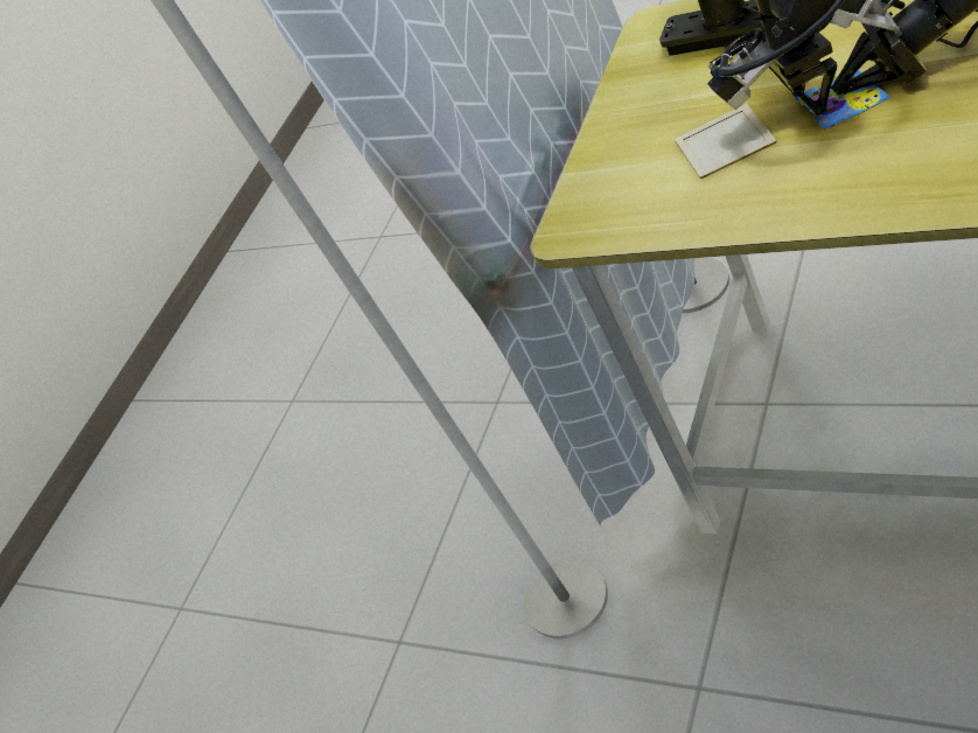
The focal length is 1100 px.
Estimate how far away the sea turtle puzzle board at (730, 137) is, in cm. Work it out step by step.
True span ≈ 10.9 cm
Edges: (687, 159), (762, 123)
Apparent span = sqrt((762 - 687)^2 + (159 - 123)^2) = 83 px
Depth = focal length * true span / apparent span = 1100 * 10.9 / 83 = 144.5 cm
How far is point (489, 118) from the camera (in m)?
1.589
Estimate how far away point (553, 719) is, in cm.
189.2
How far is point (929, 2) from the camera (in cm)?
137.3
